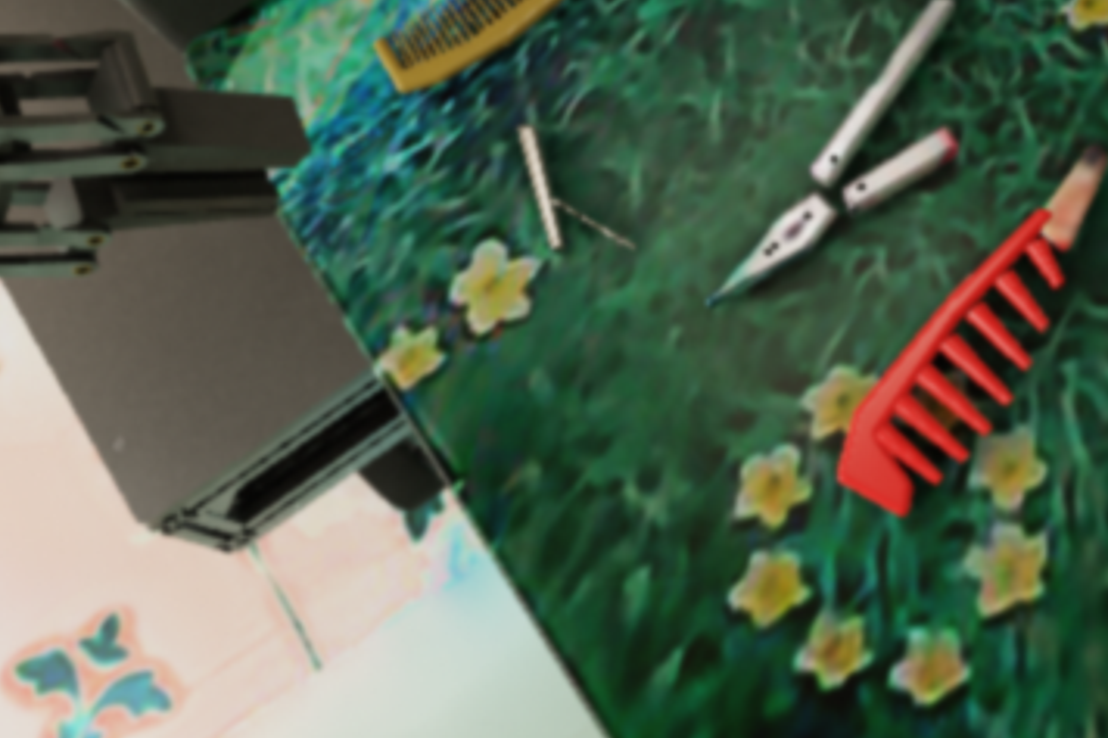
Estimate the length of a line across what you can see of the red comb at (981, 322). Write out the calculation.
Real span ≈ 4.3 cm
Endpoints: (949, 296), (1030, 364)
Span in the image = √((1030 - 949)² + (364 - 296)²) = 106 px
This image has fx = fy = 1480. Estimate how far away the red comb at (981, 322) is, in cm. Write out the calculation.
Distance from the camera = focal length × real span / span in the image = 1480 × 4.3 / 106 = 60.0 cm
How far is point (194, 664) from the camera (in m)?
1.401
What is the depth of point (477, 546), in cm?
138.6
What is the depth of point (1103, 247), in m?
0.603
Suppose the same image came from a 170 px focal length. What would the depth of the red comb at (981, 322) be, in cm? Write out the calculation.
Distance from the camera = focal length × real span / span in the image = 170 × 4.3 / 106 = 6.9 cm
